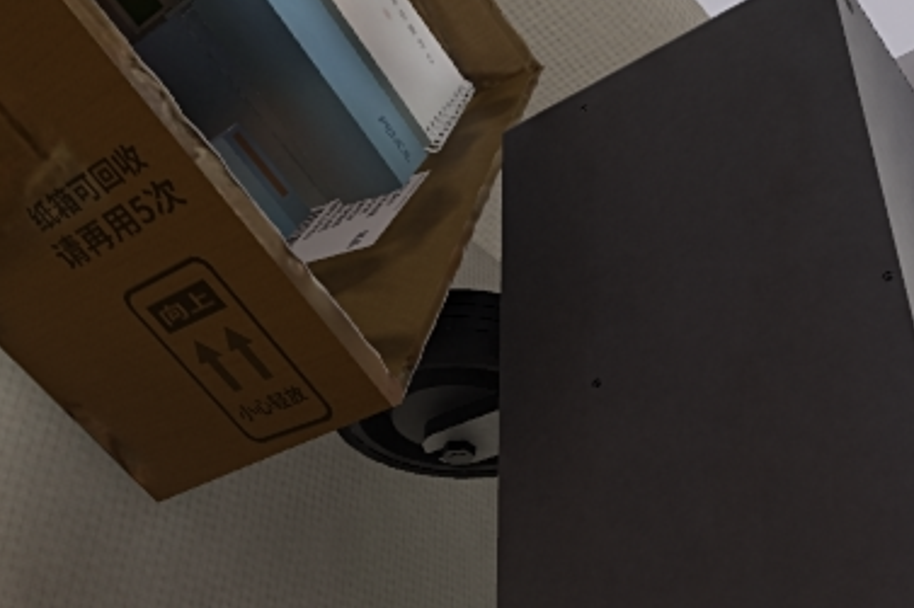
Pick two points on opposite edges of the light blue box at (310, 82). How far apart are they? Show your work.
Real size ≈ 5.8 cm
Opposite edges: (273, 111), (353, 50)
Apparent size = sqrt((353 - 273)^2 + (111 - 50)^2) = 101 px
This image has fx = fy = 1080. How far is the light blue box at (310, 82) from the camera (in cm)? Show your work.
Distance = focal length * real size / apparent size = 1080 * 5.8 / 101 = 62.0 cm
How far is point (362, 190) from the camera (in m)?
0.63
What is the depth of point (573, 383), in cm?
49.0
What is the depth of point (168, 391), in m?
0.53
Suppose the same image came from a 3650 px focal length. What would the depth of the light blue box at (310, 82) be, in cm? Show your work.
Distance = focal length * real size / apparent size = 3650 * 5.8 / 101 = 209.6 cm
